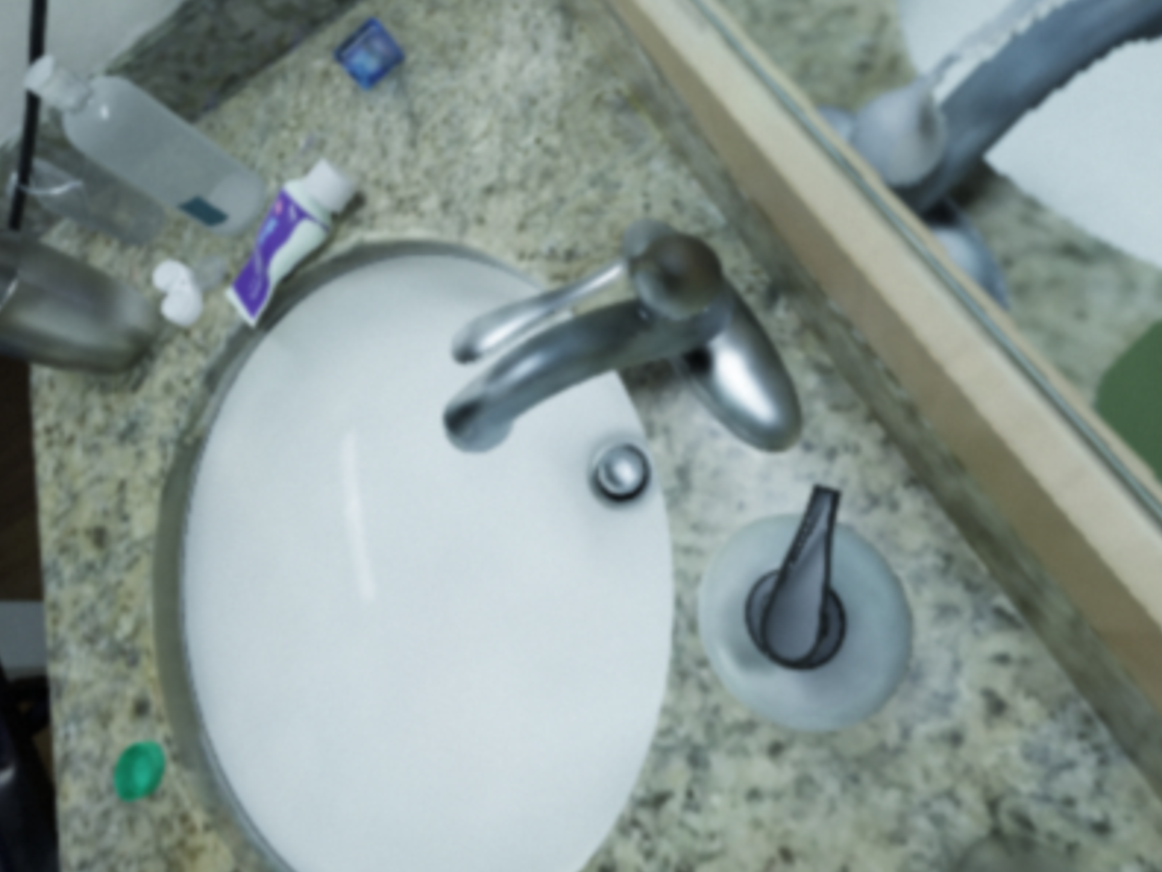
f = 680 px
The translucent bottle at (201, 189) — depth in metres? 0.502 meters
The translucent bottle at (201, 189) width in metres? 0.058 meters
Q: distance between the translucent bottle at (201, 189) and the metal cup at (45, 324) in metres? 0.138 meters
